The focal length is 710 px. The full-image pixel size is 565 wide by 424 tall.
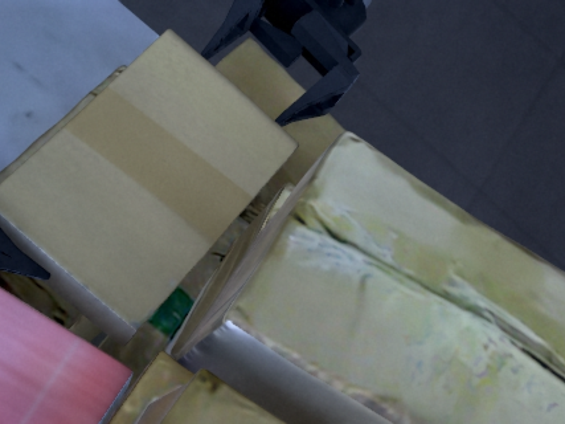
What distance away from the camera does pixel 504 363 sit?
1.141ft

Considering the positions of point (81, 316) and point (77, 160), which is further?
point (81, 316)

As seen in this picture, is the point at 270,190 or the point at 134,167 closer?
the point at 134,167

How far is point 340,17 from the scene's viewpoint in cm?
63.1

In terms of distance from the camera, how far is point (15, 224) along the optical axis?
485 mm

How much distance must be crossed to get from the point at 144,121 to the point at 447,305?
0.927 ft

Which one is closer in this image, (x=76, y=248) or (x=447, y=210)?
(x=447, y=210)

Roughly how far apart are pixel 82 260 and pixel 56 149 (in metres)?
0.08

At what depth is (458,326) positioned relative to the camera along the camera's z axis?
34.8 centimetres

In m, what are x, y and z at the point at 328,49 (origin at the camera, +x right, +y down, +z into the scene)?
(0.040, -0.139, 0.609)

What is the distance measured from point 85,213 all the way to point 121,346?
148mm

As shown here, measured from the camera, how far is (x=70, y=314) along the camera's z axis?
57.3 centimetres

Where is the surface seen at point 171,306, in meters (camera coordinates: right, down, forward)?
(-0.098, 0.083, 0.625)

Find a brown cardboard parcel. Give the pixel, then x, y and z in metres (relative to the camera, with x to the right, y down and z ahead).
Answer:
(168, 141), at (-0.085, -0.053, 0.533)

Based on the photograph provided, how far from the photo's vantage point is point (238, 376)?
41.1cm

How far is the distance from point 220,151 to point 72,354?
188 mm

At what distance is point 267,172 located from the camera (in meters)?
0.55

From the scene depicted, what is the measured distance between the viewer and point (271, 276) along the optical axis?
13.46 inches
